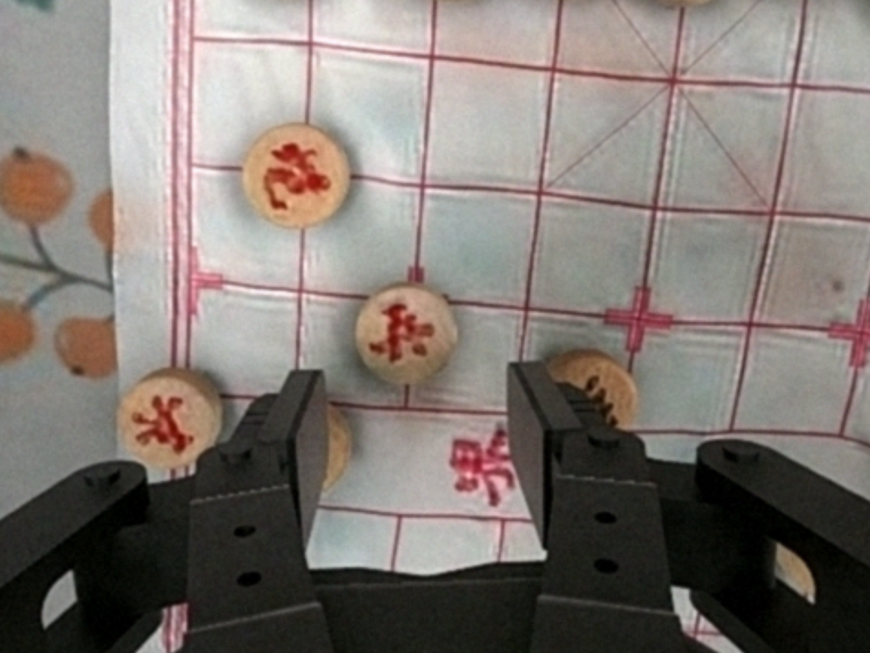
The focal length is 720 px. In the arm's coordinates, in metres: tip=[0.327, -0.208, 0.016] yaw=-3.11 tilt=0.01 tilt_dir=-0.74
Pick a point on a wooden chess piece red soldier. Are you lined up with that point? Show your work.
Wooden chess piece red soldier: at (408, 337)
Where the gripper would land: (416, 374)
Error right in the image ≈ -0.002 m
Error up in the image ≈ 0.009 m
Image right, in the arm's axes = (cos(yaw), sin(yaw)) = (cos(-3.11), sin(-3.11)) = (-1.000, -0.032)
Image up, in the arm's axes = (-sin(yaw), cos(yaw)) = (0.032, -1.000)
Move = error right · image right + error up · image up = -0.002 · (-1.000, -0.032) + 0.009 · (0.032, -1.000) = (0.002, -0.009) m
New position = tip + move = (0.327, -0.208) + (0.002, -0.009) = (0.329, -0.217) m
Distance to move = √(0.002² + (-0.009)²) = 0.009 m
Lined up (within 0.02 m)? 0.009 < 0.02, so yes
